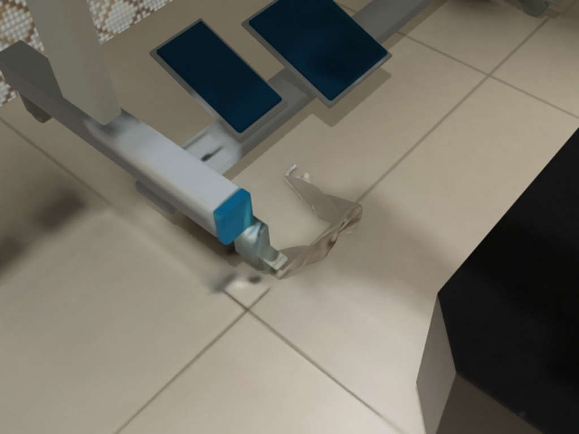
> What is the distance between the camera and the taupe fabric @ x=307, y=255?
957 millimeters
> Estimate how far from the lens the surface at x=303, y=198 is.
1067 millimeters
> Work out how far the surface at x=485, y=296 is from the taupe fabric @ x=307, y=255.
322 millimeters
> distance camera the surface at x=500, y=263
709 millimeters
> The surface at x=511, y=280 from the surface at x=442, y=291, distance?
71 millimeters
> What depth does the camera see the surface at x=485, y=296 at?
685 millimeters
